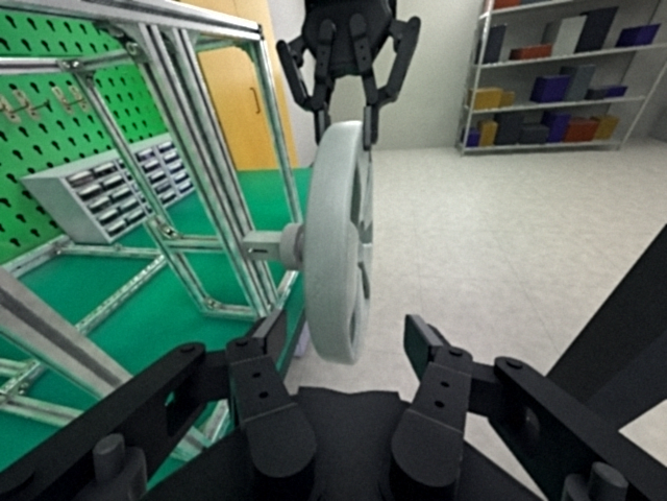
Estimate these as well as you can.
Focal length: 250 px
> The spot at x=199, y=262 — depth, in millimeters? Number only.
656
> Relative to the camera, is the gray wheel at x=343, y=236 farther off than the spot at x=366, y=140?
No.
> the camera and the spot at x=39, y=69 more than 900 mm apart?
No.
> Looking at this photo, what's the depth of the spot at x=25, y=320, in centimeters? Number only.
14.7
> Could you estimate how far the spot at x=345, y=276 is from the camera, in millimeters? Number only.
189
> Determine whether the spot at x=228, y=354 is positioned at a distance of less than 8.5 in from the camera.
Yes.
